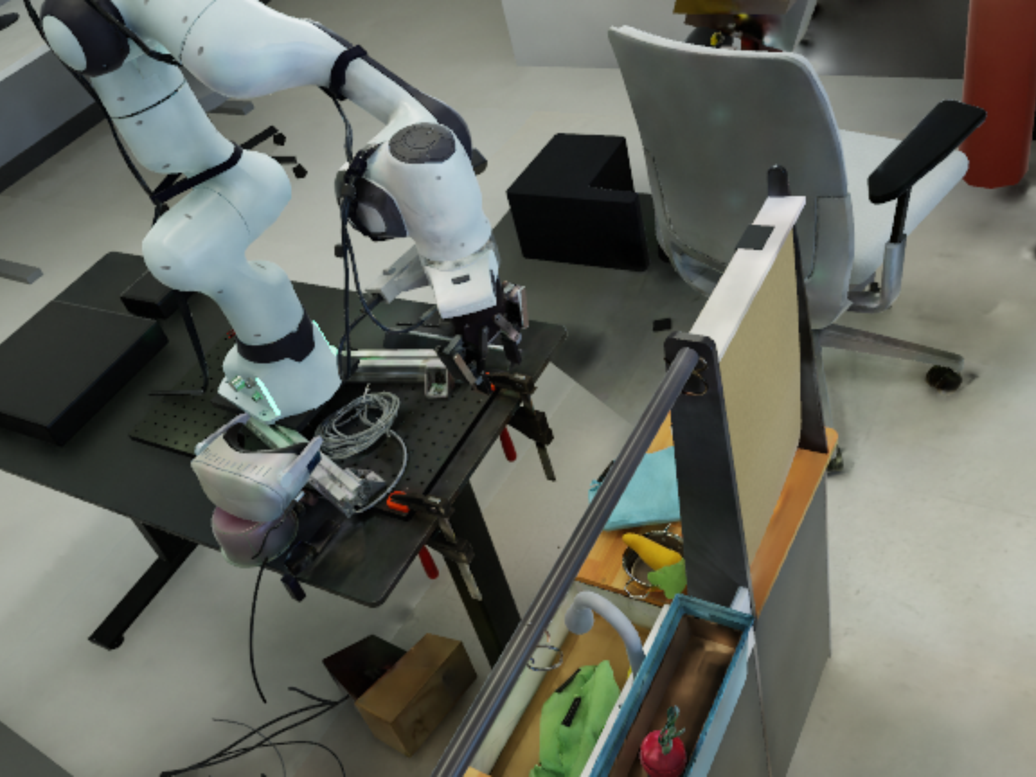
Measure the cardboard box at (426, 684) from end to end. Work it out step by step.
Physical size ≈ 25.5 cm
Edge pixels: (375, 737), (464, 647)
Size in the image = √((464 − 375)² + (737 − 647)²) = 127 px
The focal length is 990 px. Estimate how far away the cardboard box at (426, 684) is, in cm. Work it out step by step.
Depth = focal length × physical size / size in the image = 990 × 25.5 / 127 = 198.8 cm
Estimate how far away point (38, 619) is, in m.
2.512
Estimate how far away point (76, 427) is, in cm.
180.2
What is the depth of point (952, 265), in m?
2.631
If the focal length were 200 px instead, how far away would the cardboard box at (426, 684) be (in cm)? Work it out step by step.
Depth = focal length × physical size / size in the image = 200 × 25.5 / 127 = 40.2 cm
